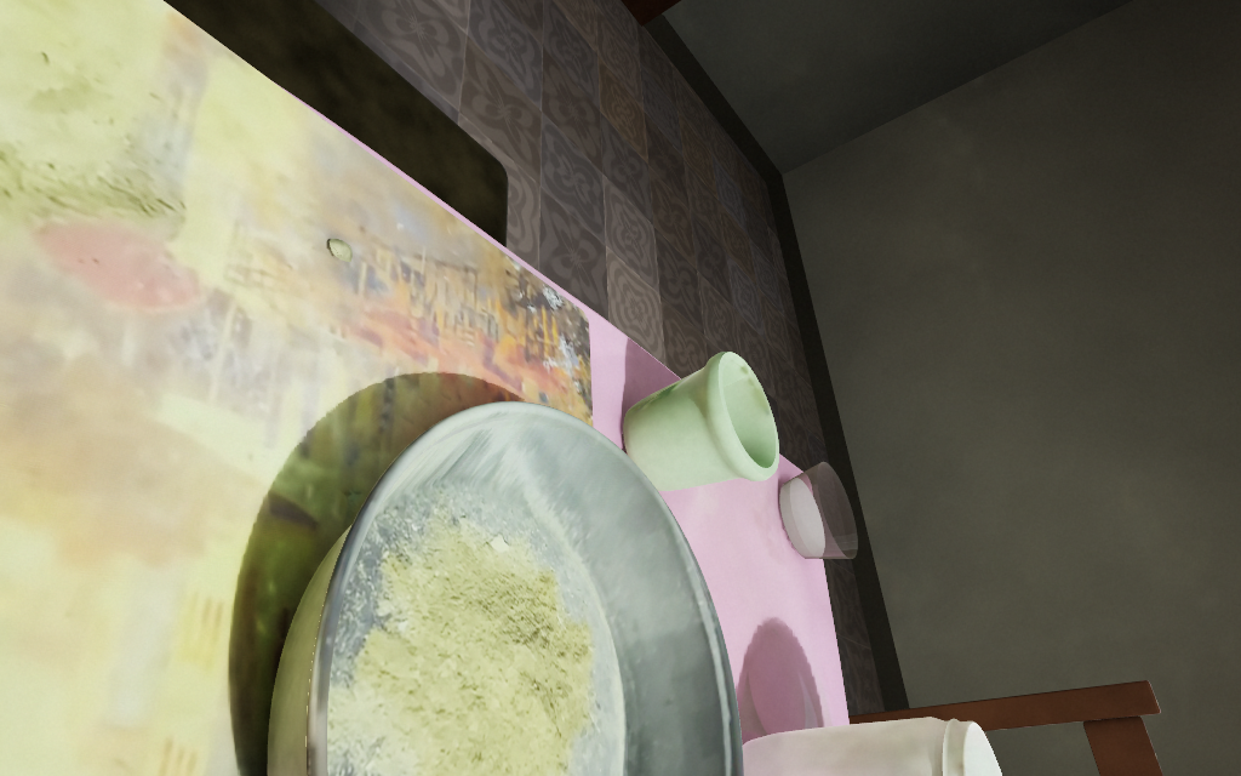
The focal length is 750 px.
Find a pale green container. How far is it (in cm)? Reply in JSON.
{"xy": [718, 445], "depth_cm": 40.7}
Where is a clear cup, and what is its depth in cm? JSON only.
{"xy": [804, 495], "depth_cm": 60.8}
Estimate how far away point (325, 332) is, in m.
0.284
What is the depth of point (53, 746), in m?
0.176
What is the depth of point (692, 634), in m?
0.359
